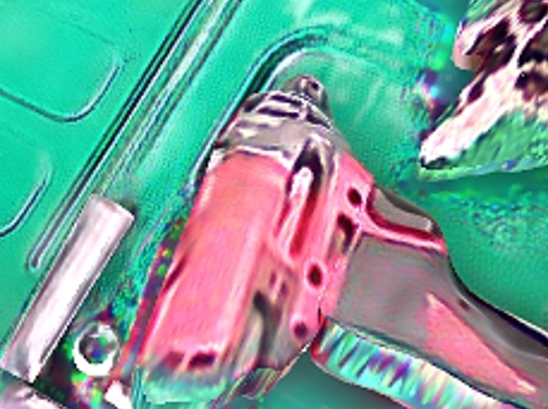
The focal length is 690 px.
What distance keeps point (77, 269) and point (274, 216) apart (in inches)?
3.87

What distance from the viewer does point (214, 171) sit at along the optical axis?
0.268 metres

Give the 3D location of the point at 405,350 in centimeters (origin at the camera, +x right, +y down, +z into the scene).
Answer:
(4.4, 5.0, 24.3)

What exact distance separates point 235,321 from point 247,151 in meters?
0.067

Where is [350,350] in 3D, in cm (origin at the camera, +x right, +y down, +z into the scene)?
(2.6, 5.2, 25.3)

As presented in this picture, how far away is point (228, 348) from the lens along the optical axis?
0.804 feet

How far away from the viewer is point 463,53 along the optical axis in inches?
11.58

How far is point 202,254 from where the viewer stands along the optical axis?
10.04 inches

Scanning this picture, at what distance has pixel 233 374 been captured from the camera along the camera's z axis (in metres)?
0.244

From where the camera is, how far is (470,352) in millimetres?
239

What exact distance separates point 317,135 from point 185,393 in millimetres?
109

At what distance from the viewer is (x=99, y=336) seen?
30.9 cm

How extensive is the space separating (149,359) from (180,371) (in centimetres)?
1.5

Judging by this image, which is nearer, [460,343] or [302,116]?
[460,343]

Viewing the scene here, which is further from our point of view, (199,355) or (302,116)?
(302,116)

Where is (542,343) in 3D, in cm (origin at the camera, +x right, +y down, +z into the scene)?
(9.3, 4.9, 25.5)

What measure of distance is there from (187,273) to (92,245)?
0.066 m

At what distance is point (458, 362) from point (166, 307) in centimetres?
10.4

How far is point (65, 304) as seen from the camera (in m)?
0.295

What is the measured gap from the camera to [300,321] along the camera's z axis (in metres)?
0.256
